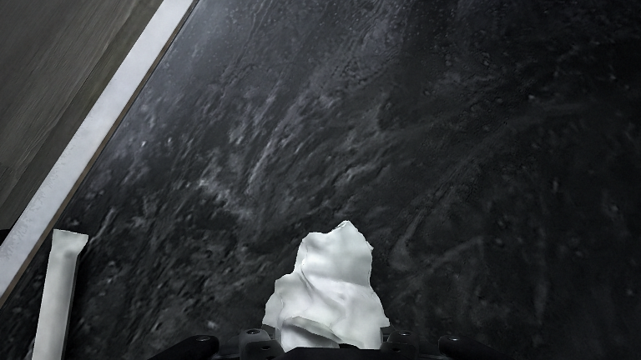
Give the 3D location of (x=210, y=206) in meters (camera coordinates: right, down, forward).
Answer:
(-0.064, 0.015, 0.201)

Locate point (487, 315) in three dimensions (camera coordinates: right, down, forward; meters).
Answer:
(0.105, 0.085, 0.216)

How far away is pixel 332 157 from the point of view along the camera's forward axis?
8.39 inches

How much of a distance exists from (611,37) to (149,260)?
13.50 inches

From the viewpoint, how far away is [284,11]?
21.8cm

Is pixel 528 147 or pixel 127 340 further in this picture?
pixel 528 147

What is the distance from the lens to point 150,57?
25.4cm

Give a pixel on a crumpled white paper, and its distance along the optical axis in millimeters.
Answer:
(321,284), 156 millimeters

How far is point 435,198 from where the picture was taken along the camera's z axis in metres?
0.219

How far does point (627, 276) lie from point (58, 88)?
1287 millimetres

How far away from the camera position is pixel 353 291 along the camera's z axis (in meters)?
0.155

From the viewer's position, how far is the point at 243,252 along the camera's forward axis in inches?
7.91

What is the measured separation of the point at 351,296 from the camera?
15.3 centimetres

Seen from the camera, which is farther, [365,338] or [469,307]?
[469,307]

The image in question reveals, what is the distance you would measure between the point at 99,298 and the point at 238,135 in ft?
0.387

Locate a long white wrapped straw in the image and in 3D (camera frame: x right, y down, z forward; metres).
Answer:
(52, 292), at (-0.136, 0.058, 0.176)

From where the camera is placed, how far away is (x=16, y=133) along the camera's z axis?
0.983 m

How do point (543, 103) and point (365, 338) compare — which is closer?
point (365, 338)

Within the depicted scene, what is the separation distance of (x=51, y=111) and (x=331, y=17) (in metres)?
1.112
